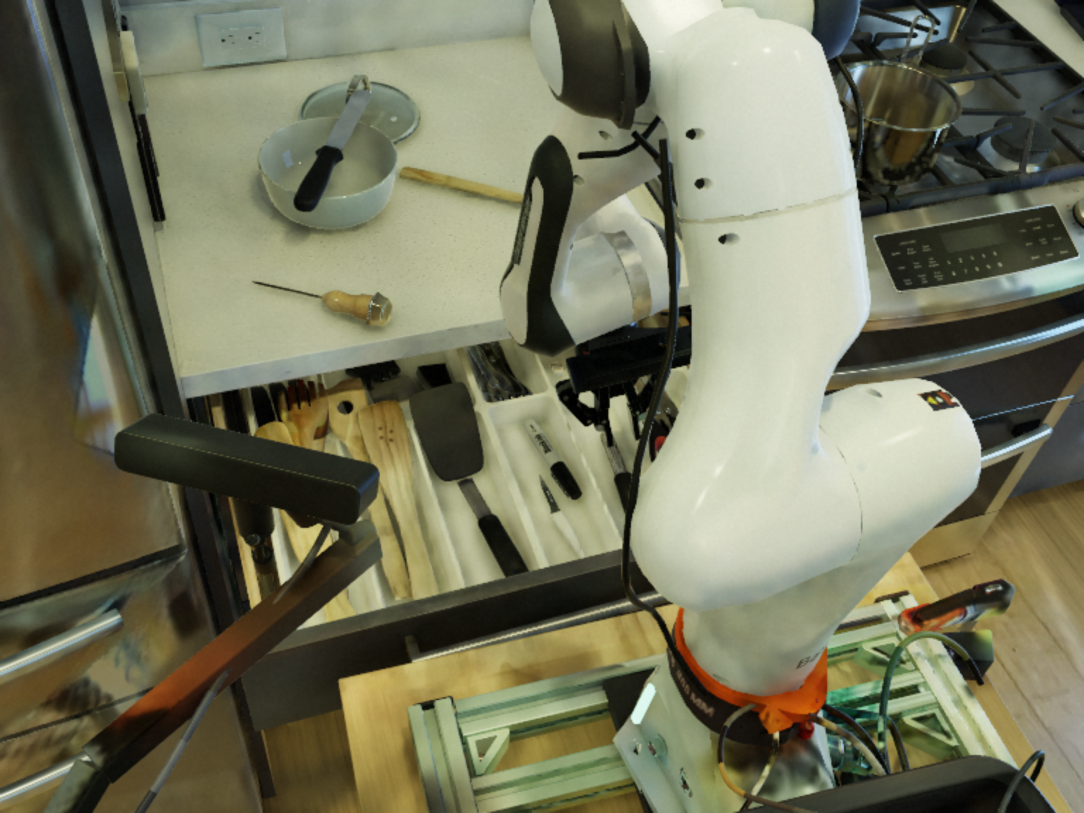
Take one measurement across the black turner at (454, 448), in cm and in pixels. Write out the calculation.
Physical size ≈ 21.0 cm
Endpoints: (434, 386), (486, 541)
Size in pixels = √((486 − 434)² + (541 − 386)²) = 163 px
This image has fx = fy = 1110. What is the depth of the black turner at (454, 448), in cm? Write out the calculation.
Distance from the camera = focal length × physical size ÷ size in pixels = 1110 × 21.0 ÷ 163 = 143.0 cm
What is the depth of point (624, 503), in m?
1.354
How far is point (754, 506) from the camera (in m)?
0.664
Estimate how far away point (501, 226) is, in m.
1.471
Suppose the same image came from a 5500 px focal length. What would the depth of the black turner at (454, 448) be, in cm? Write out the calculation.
Distance from the camera = focal length × physical size ÷ size in pixels = 5500 × 21.0 ÷ 163 = 708.6 cm
